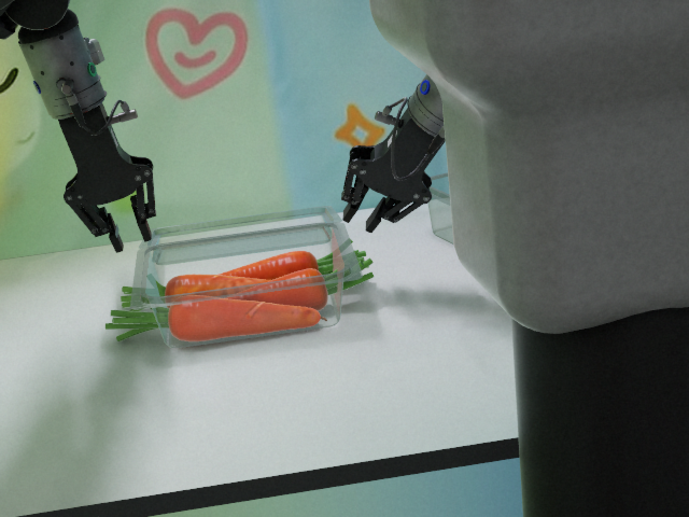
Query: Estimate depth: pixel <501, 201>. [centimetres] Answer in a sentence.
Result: It's roughly 72.8 centimetres from the lens.
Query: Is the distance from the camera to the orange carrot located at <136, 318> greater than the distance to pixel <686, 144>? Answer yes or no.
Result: Yes.
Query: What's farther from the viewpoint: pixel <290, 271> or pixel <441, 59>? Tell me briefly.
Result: Looks like pixel <290, 271>.
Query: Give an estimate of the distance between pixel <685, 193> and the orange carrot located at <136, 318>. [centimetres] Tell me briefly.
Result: About 61.2 centimetres apart.
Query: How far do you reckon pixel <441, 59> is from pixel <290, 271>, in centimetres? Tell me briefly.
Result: Around 60.8 centimetres, point to point.
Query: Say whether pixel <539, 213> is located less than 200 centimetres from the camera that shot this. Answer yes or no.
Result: Yes.
